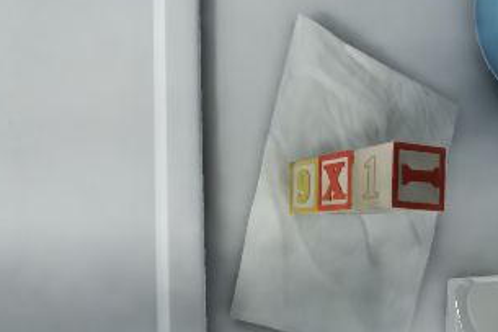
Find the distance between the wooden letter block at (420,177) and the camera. about 27.6 cm
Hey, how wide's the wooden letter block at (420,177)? about 4.1 cm
